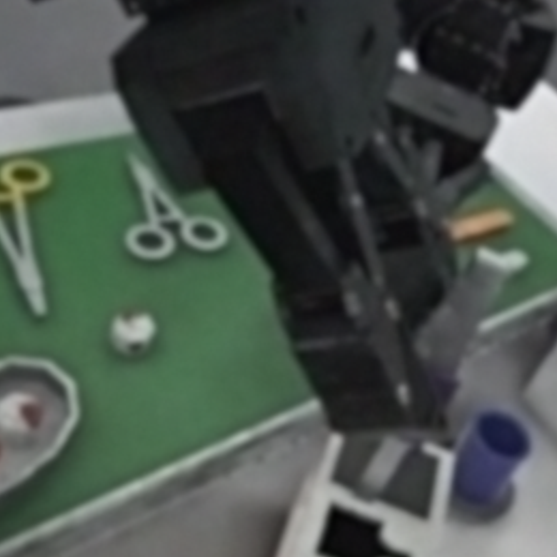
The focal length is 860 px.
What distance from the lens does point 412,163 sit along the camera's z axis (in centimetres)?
30.2

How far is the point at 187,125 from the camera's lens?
0.23 meters

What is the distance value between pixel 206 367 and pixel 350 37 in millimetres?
251

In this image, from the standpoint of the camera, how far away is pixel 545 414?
574 mm

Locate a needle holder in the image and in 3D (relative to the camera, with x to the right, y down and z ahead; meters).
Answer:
[24, 275], at (-0.130, -0.003, 0.456)

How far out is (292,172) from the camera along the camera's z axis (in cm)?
25.4

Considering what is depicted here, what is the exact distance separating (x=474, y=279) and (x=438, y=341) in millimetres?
27

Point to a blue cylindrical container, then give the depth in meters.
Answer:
[508, 444], 0.510 meters

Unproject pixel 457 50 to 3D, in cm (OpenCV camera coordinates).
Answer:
(11.4, -14.6, 53.6)

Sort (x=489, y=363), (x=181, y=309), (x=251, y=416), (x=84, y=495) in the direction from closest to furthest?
(x=84, y=495) → (x=251, y=416) → (x=181, y=309) → (x=489, y=363)

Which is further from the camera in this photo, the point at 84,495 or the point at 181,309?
the point at 181,309

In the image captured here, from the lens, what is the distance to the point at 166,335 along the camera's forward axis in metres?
0.46

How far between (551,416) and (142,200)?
301mm

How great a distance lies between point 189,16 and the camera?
22.9 cm

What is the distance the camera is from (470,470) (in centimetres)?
49.3

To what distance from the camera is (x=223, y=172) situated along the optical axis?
22.3cm

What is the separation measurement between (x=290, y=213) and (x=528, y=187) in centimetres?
61.1

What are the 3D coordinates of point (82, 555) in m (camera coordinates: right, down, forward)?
(-0.095, 0.134, 0.441)
